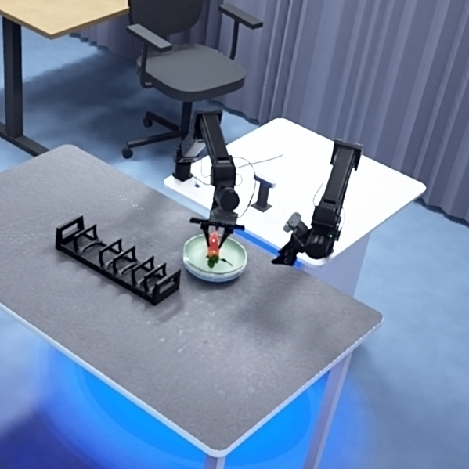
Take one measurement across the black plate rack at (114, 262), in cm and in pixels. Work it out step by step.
Physical span: about 43.0 cm
Edges: (56, 227), (175, 292)
Span in the image = sqrt((175 - 56)^2 + (292 - 227)^2) = 136 px
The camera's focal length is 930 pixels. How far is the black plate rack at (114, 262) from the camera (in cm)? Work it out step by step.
Depth = focal length * physical span / span in the image = 930 * 43.0 / 136 = 294.0 cm
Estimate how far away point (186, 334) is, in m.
2.702
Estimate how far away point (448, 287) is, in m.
4.299
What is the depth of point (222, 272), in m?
2.850
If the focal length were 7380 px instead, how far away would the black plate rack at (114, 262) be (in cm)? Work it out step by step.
Depth = focal length * physical span / span in the image = 7380 * 43.0 / 136 = 2333.4 cm
